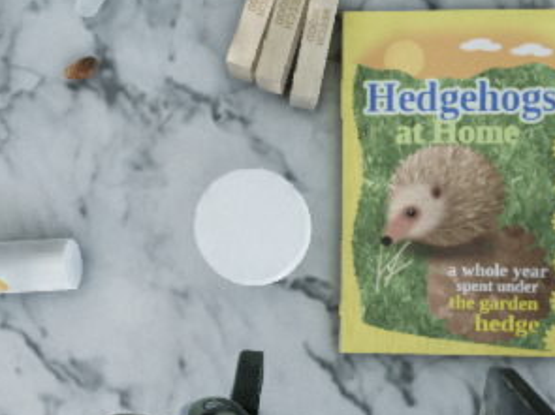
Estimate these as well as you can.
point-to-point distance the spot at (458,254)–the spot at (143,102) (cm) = 20.0
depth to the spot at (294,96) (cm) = 30.6
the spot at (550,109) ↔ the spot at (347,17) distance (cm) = 12.3
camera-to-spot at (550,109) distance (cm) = 31.6
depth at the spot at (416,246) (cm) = 30.9
